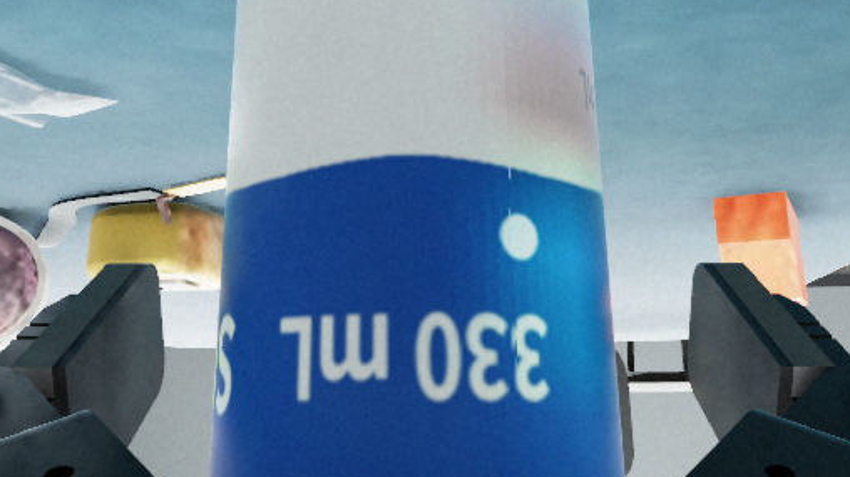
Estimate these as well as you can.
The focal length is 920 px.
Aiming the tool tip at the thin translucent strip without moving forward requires 10.8 centimeters left and 1.9 centimeters up.
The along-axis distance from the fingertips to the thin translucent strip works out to 8.6 centimeters.
